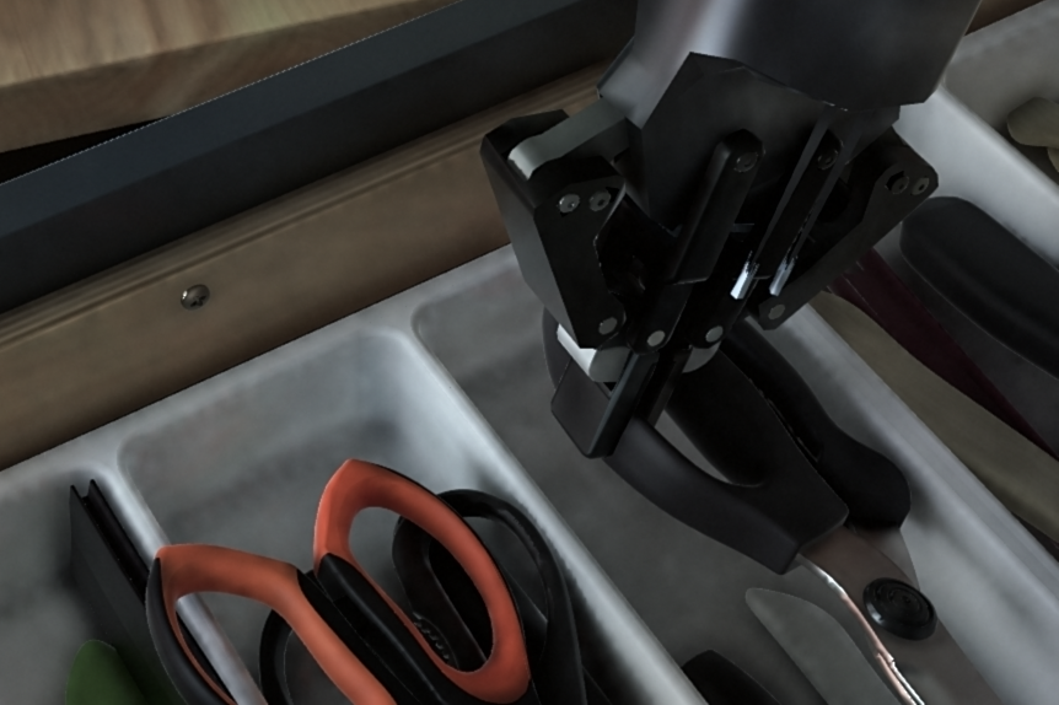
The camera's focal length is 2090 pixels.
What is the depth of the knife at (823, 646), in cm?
56.7
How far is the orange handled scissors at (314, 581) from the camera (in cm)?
53.4
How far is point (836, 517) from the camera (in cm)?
53.2
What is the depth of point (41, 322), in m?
0.554
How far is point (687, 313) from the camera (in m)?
0.525
